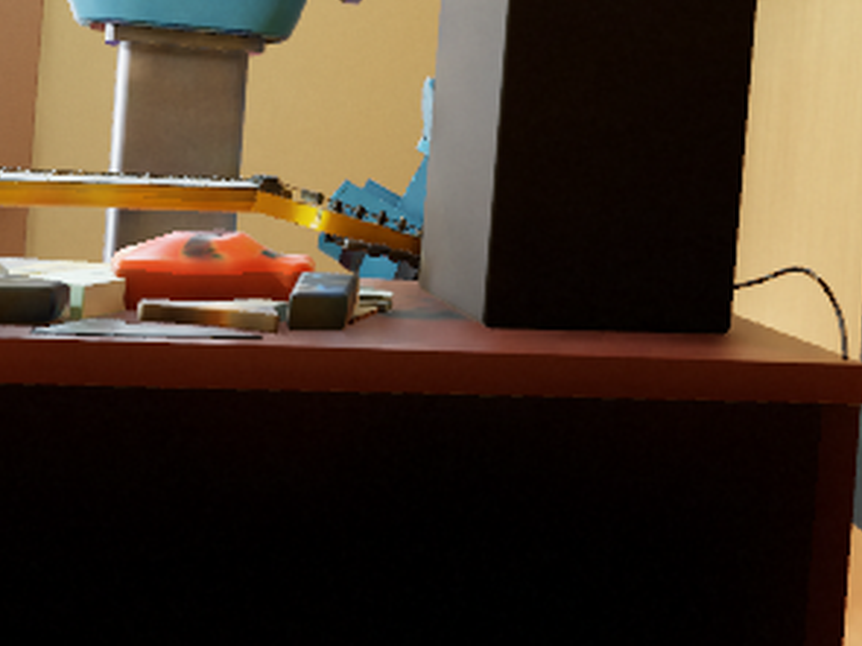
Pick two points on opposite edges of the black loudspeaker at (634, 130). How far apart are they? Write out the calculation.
Physical size ≈ 21.2 cm
Edge pixels: (433, 114), (744, 139)
Size in pixels = √((744 - 433)² + (139 - 114)²) = 312 px
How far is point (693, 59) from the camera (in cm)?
83.3
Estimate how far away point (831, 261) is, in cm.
254.1
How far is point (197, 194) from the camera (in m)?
0.891
